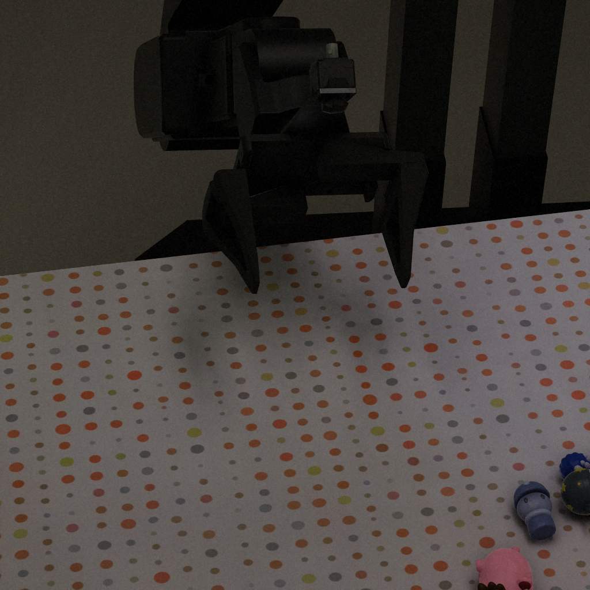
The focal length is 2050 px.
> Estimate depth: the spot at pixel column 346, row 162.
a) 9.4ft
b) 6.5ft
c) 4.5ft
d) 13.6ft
c)
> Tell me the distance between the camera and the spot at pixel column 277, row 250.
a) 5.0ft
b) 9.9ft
a)
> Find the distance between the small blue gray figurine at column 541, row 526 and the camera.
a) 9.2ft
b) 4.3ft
b)
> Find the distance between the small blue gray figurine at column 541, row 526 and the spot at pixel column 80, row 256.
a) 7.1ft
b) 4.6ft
b)
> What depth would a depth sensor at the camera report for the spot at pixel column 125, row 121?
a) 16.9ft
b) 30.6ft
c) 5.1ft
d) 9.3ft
d)
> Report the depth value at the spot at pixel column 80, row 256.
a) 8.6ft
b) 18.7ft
a)
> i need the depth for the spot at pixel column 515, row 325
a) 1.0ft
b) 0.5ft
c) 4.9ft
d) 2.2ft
c)
